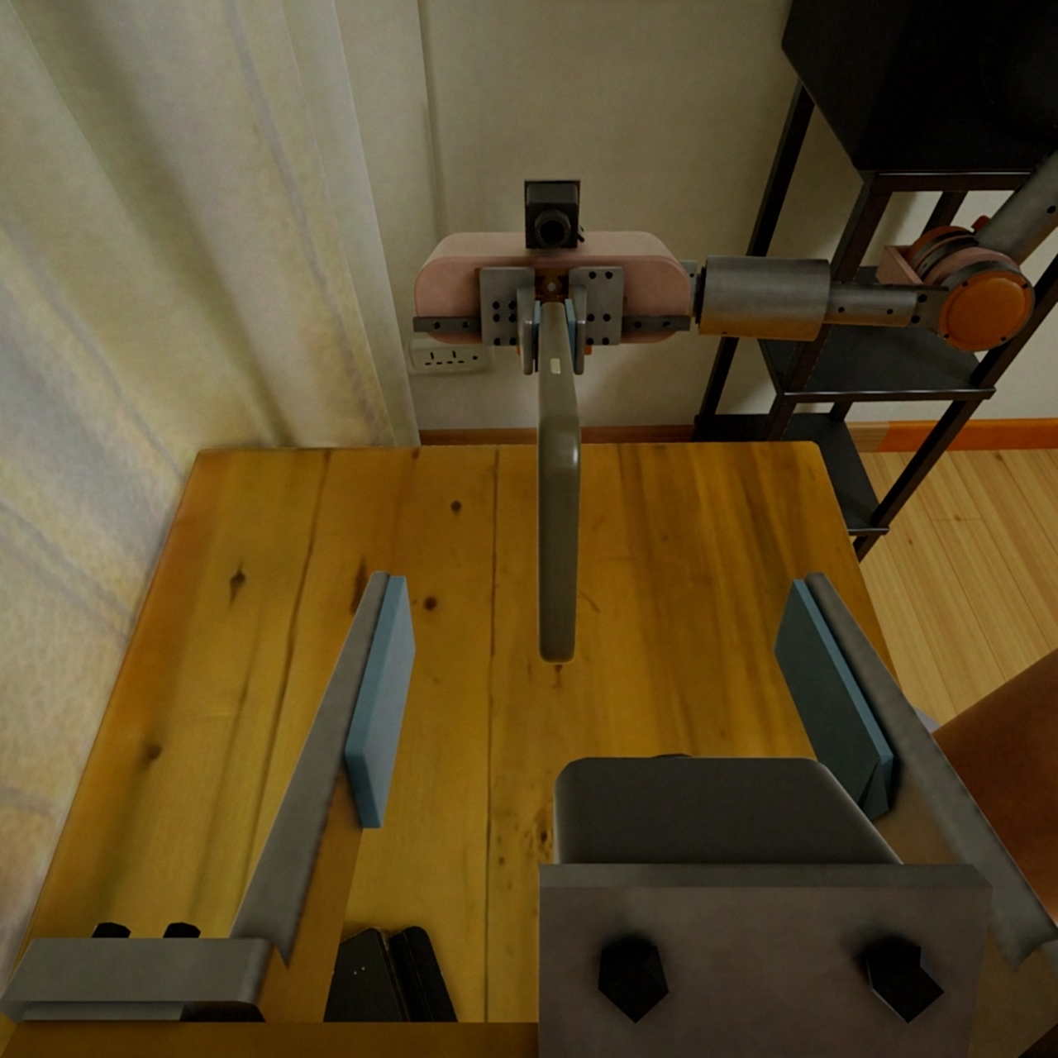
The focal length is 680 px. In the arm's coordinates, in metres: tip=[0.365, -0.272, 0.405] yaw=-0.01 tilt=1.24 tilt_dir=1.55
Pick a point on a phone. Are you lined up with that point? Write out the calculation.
Phone: at (558, 567)
Where the gripper would land if it went straight down: (547, 873)
Gap right in the picture ~ -0.006 m
Gap up in the picture ~ 0.029 m
Picture right, in the arm's axes = (cos(yaw), sin(yaw)) = (cos(-0.01), sin(-0.01)) = (1.000, -0.010)
Picture up, in the arm's axes = (-sin(yaw), cos(yaw)) = (0.010, 1.000)
Move = gap right * picture right + gap up * picture up = -0.006 * (1.000, -0.010) + 0.029 * (0.010, 1.000) = (-0.006, 0.029) m
Target = tip + move = (0.365, -0.272) + (-0.006, 0.029) = (0.359, -0.243) m
Distance to move = sqrt((-0.006)**2 + 0.029**2) = 0.030 m
Lined up (within 0.02 m)? 0.030 >= 0.02, so no
